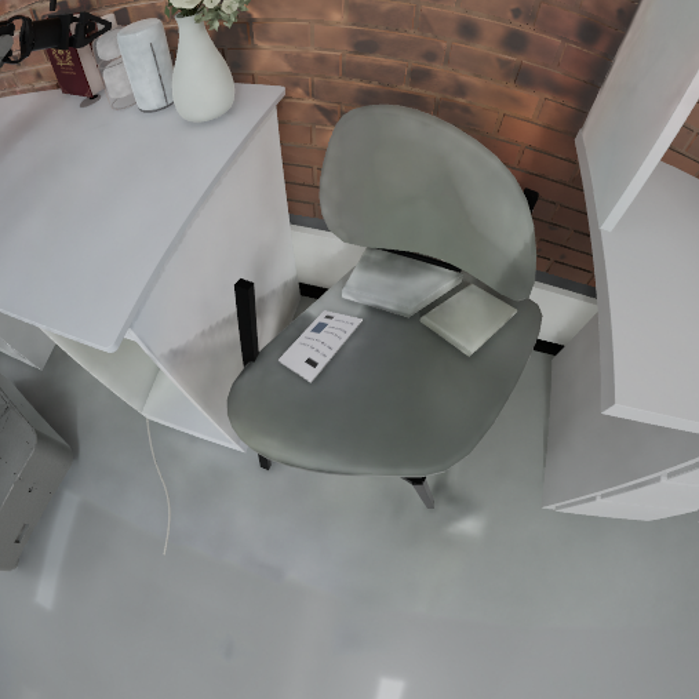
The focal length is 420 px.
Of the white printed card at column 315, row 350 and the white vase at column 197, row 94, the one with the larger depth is the white printed card.
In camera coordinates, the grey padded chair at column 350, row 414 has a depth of 739 millimetres.
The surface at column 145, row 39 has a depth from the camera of 541 millimetres.
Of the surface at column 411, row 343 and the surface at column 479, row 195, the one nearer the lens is the surface at column 479, row 195.
